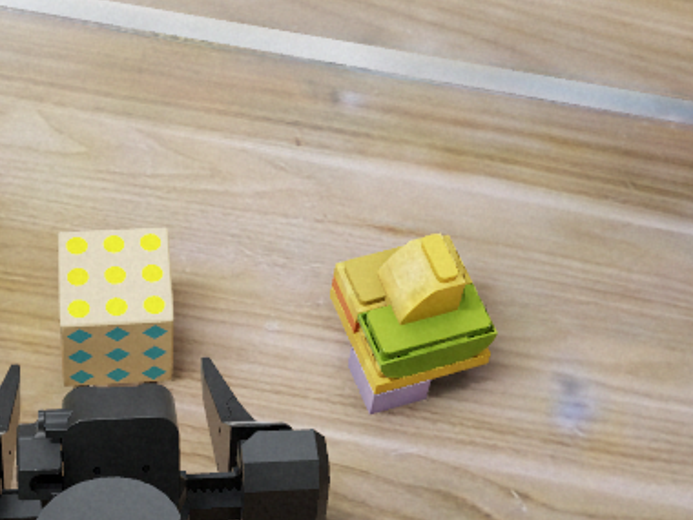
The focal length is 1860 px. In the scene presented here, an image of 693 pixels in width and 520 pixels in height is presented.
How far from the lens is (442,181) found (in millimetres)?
1054

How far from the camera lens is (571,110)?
43.12 inches

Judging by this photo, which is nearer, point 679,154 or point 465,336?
point 465,336

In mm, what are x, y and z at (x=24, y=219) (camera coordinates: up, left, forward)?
(22, 174, 1008)

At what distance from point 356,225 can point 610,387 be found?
0.542 ft

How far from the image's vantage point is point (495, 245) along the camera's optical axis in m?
1.032

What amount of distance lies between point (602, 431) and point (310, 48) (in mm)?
295

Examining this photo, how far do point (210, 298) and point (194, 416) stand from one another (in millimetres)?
74

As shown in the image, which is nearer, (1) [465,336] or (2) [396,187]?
(1) [465,336]

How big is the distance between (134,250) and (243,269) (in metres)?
0.087

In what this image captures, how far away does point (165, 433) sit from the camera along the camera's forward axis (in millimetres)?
765

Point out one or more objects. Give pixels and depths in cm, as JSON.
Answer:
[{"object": "yellow brick", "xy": [418, 291], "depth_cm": 91.9}, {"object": "lilac brick", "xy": [371, 404], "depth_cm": 95.2}, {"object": "green brick", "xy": [433, 349], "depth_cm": 92.9}, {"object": "patterned cube", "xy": [124, 329], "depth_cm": 91.4}]

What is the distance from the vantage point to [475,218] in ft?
3.417

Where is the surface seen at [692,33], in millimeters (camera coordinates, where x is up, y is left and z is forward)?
(138, -211, 1142)

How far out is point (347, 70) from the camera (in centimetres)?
109.5

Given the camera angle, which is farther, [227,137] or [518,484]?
[227,137]

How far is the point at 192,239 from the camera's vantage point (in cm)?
101.2

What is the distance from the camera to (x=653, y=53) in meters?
1.129
